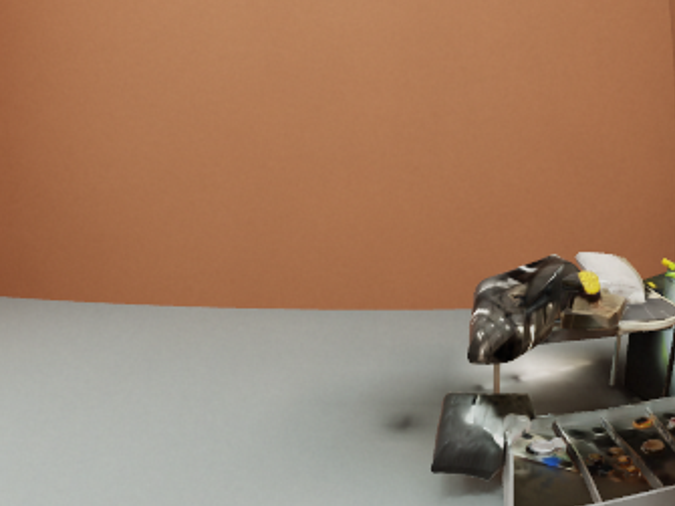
Tell me how far into the scene the grey organizer box at pixel (671, 452) sits, measured from the camera. Roughly is fine. Answer: The grey organizer box at pixel (671, 452) sits 0.8 m from the camera.
Say which is nearer to the lens: pixel (365, 232) or pixel (526, 472). Answer: Of pixel (365, 232) and pixel (526, 472), the shallower in depth is pixel (526, 472).
For the log: distance between pixel (486, 89) and the grey organizer box at pixel (671, 452)? Roughly is fine. Answer: Straight-line distance, pixel (486, 89) to the grey organizer box at pixel (671, 452): 1.3 m.
